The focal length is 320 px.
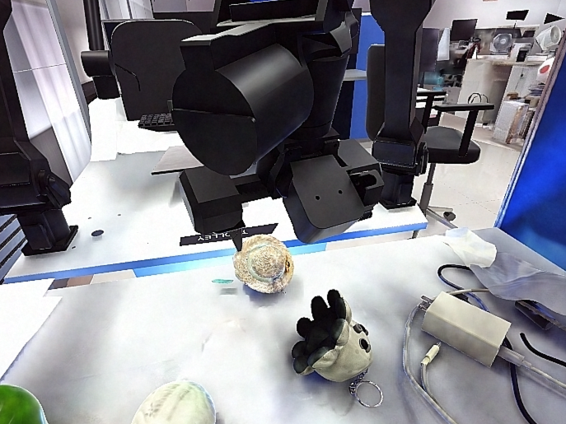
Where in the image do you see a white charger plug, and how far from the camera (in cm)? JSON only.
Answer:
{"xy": [484, 332], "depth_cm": 31.4}

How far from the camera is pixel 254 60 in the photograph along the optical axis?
159 mm

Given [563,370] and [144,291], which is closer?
[563,370]

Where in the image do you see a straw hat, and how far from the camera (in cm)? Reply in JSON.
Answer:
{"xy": [261, 267], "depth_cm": 37.4}

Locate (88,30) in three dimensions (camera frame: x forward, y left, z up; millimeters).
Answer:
(859, 530, 492)

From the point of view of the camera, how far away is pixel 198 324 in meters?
0.362

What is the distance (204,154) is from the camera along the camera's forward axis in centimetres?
17.8

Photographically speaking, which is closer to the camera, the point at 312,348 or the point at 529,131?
the point at 312,348

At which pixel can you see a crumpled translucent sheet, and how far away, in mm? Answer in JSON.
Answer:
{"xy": [470, 248], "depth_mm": 424}

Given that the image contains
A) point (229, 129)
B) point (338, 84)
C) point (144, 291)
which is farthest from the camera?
point (144, 291)

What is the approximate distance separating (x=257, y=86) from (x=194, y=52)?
32 millimetres

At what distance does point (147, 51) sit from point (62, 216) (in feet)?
4.423

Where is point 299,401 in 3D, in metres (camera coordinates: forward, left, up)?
(0.284, -0.014, -0.170)

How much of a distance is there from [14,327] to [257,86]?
41.1 centimetres

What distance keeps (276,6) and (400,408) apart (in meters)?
0.319

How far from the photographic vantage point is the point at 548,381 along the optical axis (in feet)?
0.989

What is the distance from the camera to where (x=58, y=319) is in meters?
0.370

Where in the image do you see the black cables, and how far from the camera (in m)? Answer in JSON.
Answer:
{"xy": [512, 374], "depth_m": 0.304}

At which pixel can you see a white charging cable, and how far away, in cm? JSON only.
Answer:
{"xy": [436, 405], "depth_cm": 25.7}

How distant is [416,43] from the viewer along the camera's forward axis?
0.412 metres

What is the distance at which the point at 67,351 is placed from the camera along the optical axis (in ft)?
1.082

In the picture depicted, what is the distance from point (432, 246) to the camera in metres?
0.495
